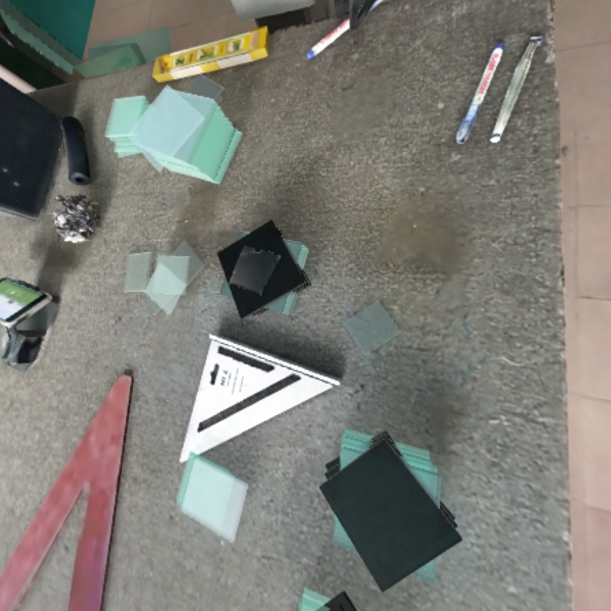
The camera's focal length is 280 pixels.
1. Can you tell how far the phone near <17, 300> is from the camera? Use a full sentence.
The phone near <17, 300> lies at roughly 453 millimetres from the camera.
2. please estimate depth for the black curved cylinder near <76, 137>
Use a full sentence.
Measured from the camera, the black curved cylinder near <76, 137> is 495 millimetres away.
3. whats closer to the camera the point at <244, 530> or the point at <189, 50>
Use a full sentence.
Comparing the point at <244, 530> and the point at <189, 50>, the smaller distance from the camera belongs to the point at <244, 530>.
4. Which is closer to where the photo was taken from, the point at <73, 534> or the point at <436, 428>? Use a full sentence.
Of the point at <73, 534> and the point at <436, 428>, the lower depth value goes to the point at <436, 428>.
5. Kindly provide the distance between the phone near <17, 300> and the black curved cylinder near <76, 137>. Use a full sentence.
Measured point to point, the phone near <17, 300> and the black curved cylinder near <76, 137> are 337 millimetres apart.
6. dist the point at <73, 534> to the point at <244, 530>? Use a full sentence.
As the crow flies, the point at <73, 534> to the point at <244, 530> is 314 millimetres.
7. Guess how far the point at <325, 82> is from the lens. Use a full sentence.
In camera coordinates, the point at <325, 82> has a depth of 411 millimetres.
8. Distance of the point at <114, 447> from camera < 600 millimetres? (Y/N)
Y
